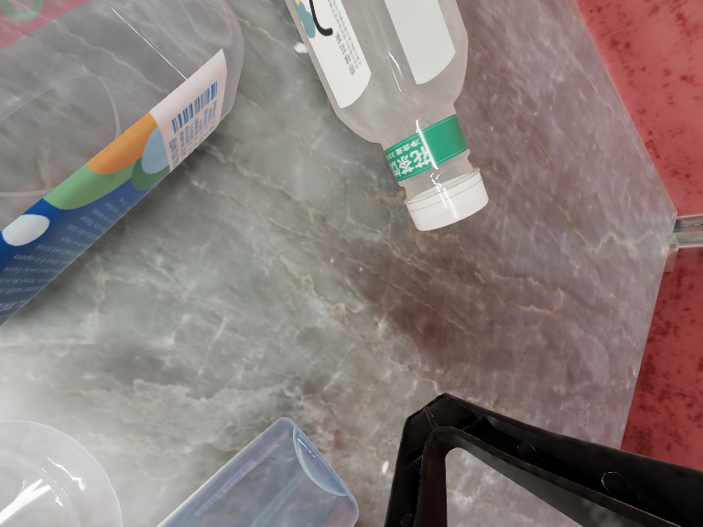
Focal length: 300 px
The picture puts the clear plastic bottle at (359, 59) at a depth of 5 inches.
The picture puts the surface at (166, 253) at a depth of 5 inches.
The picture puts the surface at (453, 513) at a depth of 8 inches.
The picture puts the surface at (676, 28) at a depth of 11 inches.
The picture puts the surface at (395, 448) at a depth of 7 inches.
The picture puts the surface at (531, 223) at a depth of 10 inches.
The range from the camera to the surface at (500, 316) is 9 inches.
